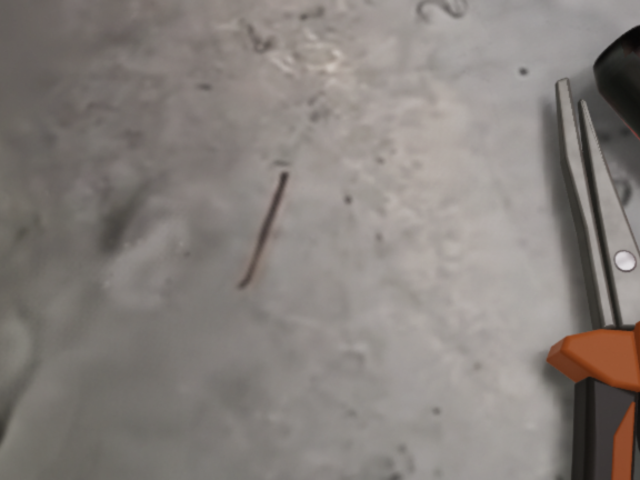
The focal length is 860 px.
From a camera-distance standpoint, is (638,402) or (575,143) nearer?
(638,402)

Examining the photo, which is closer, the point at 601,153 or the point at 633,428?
the point at 633,428

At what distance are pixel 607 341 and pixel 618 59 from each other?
0.302ft

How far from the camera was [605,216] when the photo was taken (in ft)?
0.904

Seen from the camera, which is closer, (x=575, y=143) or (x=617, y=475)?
(x=617, y=475)

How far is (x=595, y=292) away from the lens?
0.879 ft

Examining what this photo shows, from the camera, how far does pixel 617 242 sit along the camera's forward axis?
273 millimetres

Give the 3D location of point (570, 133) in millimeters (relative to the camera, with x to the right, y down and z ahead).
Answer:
(83, -35, 286)

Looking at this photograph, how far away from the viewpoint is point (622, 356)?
0.840 ft

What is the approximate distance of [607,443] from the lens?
0.248 metres

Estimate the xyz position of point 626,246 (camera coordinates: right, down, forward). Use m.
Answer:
(0.096, 0.002, 0.273)

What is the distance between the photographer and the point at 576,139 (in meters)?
0.285

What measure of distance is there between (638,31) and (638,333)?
3.85 inches

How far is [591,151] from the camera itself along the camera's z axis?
28.4 cm

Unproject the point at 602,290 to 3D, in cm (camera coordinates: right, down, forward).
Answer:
(8.7, 1.6, 26.7)

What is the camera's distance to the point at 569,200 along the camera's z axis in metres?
0.284

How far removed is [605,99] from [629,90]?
13 millimetres

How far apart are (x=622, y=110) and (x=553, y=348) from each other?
0.083 metres

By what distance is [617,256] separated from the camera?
27.1cm

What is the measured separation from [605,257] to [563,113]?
0.167 feet

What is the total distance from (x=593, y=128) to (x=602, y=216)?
0.032 metres
